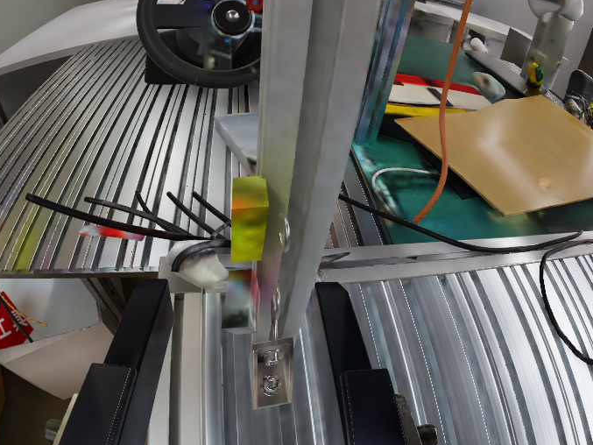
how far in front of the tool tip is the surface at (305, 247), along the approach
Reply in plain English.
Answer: 5 centimeters along the approach axis.
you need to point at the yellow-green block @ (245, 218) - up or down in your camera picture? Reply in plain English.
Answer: Looks like up.
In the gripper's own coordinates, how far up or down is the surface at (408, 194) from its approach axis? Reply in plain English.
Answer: Move the gripper 8 centimeters down.
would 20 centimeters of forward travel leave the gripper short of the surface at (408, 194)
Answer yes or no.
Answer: yes
